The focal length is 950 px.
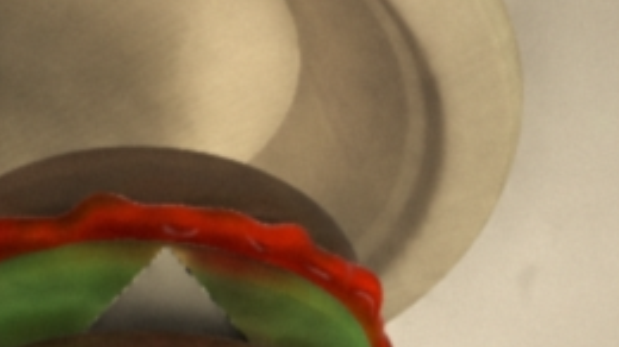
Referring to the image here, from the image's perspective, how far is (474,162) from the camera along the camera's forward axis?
0.599 ft

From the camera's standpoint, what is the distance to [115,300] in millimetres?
122

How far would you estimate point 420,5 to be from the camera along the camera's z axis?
15.5cm

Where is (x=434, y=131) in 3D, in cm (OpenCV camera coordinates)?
(2.3, -0.8, 18.0)

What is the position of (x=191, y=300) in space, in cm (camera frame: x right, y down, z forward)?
(-1.5, 1.7, 12.3)

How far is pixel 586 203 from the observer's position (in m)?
0.25

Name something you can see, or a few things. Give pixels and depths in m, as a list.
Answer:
- toy hamburger [74,338]: 0.117 m

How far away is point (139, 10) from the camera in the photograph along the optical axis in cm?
19.0

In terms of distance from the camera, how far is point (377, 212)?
0.20m

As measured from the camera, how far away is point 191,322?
12.7 cm

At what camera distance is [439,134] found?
17.9 centimetres
